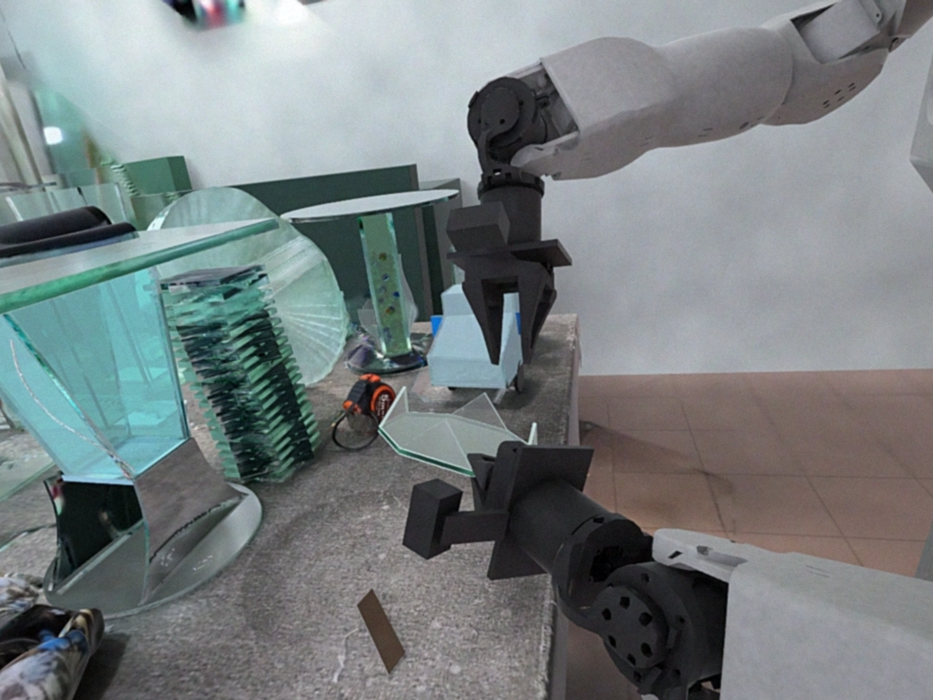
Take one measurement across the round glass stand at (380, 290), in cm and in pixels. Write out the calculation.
True span: about 29.2 cm
Edge pixels: (368, 196), (392, 374)
Span in pixels = sqrt((392 - 368)^2 + (374 - 196)^2) = 180 px
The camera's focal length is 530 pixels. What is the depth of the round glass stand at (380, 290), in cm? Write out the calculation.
Depth = focal length * true span / span in pixels = 530 * 29.2 / 180 = 86.0 cm
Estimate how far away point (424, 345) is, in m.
0.972
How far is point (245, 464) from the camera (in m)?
0.623
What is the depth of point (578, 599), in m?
0.327
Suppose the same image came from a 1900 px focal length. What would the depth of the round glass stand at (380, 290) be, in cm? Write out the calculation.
Depth = focal length * true span / span in pixels = 1900 * 29.2 / 180 = 308.2 cm
